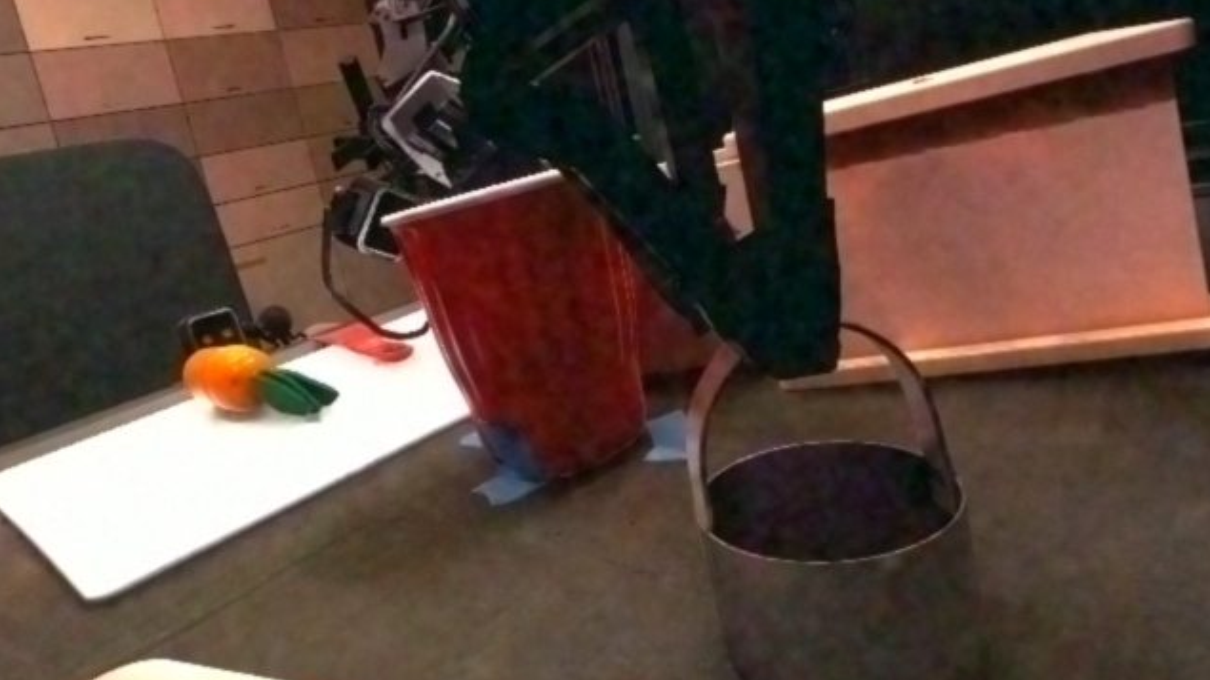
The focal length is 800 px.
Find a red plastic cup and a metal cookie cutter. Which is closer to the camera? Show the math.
Red plastic cup: pixel (502, 284), depth ≈ 28.0 cm
Metal cookie cutter: pixel (822, 543), depth ≈ 20.5 cm
Depths: 20.5 < 28.0
Closer: metal cookie cutter
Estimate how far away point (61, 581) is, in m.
0.317
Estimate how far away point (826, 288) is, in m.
0.130
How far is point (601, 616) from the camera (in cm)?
20.9
